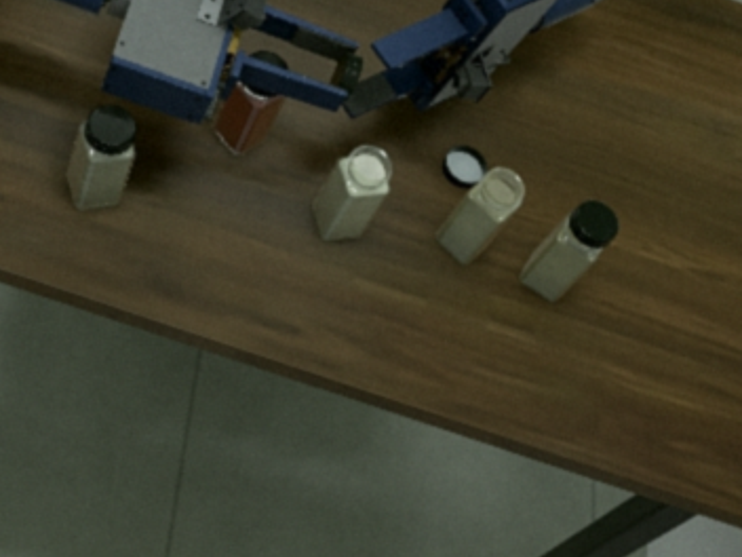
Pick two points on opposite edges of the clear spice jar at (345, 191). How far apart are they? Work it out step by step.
Actual size ≈ 5.0 cm
Edge pixels: (326, 180), (377, 210)
Apparent size = √((377 − 326)² + (210 − 180)²) = 59 px
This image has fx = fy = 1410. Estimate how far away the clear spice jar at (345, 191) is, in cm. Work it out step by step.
Distance from the camera = focal length × actual size / apparent size = 1410 × 5.0 / 59 = 119.5 cm
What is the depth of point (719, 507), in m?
1.207
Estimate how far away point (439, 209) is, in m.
1.281
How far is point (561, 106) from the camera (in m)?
1.376
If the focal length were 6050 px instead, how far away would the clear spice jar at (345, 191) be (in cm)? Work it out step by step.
Distance from the camera = focal length × actual size / apparent size = 6050 × 5.0 / 59 = 512.7 cm
